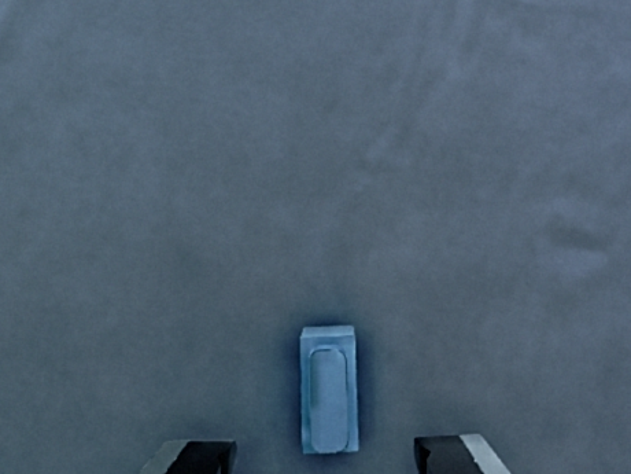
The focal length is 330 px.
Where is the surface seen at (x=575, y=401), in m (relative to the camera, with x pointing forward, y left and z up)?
(0.104, -0.084, -0.051)

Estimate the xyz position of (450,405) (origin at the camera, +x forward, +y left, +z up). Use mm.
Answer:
(107, -44, -52)

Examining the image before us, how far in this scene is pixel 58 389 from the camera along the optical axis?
0.383ft

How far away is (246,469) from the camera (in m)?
0.113

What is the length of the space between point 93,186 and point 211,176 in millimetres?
39

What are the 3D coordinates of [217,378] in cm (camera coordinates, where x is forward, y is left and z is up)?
(11.3, 2.9, -4.2)

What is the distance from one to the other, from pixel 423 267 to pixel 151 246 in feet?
0.293

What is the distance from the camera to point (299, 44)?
109mm

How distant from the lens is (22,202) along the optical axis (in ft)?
0.384

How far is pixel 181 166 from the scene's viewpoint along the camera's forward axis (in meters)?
0.113

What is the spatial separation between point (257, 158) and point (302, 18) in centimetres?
5.3

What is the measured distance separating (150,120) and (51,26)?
0.163 ft

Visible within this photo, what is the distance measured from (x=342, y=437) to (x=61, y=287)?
99 millimetres

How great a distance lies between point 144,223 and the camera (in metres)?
0.114

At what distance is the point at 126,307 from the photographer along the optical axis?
0.377 feet

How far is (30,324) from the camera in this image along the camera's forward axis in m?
0.117

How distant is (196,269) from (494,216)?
10.0cm

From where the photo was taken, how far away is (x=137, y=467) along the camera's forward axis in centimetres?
11.5
